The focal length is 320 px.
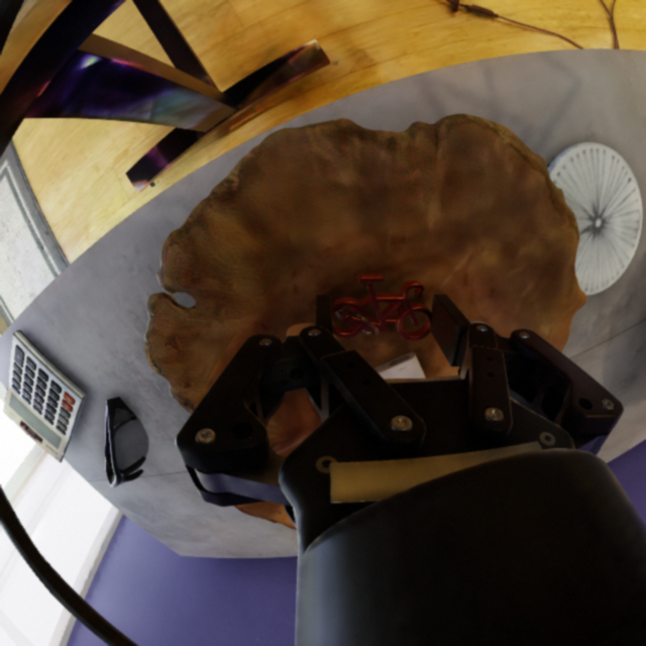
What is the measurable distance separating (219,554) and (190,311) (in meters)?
0.455

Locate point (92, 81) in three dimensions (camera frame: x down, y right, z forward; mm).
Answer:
(-273, -260, 226)

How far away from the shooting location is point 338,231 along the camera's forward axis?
15.0 cm

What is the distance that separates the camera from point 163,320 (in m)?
0.147

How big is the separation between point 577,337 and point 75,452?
0.545m

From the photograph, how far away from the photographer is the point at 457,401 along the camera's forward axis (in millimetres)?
88

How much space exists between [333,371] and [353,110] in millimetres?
135

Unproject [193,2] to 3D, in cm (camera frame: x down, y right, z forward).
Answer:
(-96.3, -39.0, 57.3)

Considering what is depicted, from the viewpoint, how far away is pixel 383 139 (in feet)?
0.353

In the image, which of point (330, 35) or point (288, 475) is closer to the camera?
point (288, 475)

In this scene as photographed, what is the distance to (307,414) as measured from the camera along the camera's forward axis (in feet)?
0.690

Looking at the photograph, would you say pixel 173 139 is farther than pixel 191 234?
Yes

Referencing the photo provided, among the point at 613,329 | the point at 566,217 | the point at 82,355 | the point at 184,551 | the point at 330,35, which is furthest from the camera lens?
the point at 330,35

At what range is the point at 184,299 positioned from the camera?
0.198 meters

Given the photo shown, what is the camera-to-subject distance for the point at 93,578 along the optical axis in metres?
0.440

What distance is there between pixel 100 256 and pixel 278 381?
166 mm

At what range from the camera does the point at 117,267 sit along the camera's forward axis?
0.189 m
